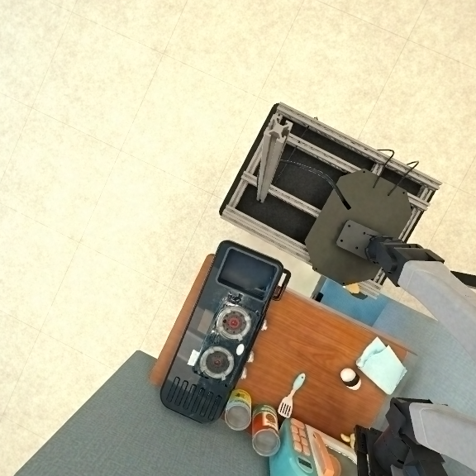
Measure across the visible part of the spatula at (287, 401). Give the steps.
Physical span ≈ 10.8 cm
Edge pixels: (282, 416), (297, 376)
Span in pixels = sqrt((297 - 282)^2 + (416 - 376)^2) = 43 px
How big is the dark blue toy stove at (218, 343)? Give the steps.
Physical span ≈ 46.5 cm
Edge pixels: (187, 417), (258, 251)
Span in pixels = sqrt((258 - 187)^2 + (417 - 251)^2) = 181 px
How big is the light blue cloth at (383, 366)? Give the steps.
Physical span ≈ 11.5 cm
Edge pixels: (365, 349), (399, 381)
Span in pixels = sqrt((399 - 365)^2 + (381 - 349)^2) = 47 px
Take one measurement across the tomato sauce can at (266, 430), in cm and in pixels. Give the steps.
Physical span ≈ 6.1 cm
Edge pixels: (253, 430), (278, 430)
Span in pixels = 278 - 253 = 25 px
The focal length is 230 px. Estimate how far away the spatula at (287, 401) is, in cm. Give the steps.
Distance = focal length * physical span / span in pixels = 230 * 10.8 / 43 = 57.8 cm
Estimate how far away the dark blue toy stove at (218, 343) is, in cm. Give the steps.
Distance = focal length * physical span / span in pixels = 230 * 46.5 / 181 = 59.1 cm
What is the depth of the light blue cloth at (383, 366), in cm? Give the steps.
Distance = focal length * physical span / span in pixels = 230 * 11.5 / 47 = 56.3 cm
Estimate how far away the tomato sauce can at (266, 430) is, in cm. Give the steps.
Distance = focal length * physical span / span in pixels = 230 * 6.1 / 25 = 56.1 cm
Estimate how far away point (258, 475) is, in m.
0.536
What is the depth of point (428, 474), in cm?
36.5
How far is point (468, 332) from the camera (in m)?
0.295
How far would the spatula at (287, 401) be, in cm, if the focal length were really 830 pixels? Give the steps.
Distance = focal length * physical span / span in pixels = 830 * 10.8 / 43 = 208.5 cm
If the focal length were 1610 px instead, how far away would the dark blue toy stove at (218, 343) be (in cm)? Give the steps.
Distance = focal length * physical span / span in pixels = 1610 * 46.5 / 181 = 413.6 cm
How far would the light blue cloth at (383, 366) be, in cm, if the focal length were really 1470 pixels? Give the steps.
Distance = focal length * physical span / span in pixels = 1470 * 11.5 / 47 = 359.7 cm
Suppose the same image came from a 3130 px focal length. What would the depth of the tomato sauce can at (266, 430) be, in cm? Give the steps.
Distance = focal length * physical span / span in pixels = 3130 * 6.1 / 25 = 763.7 cm
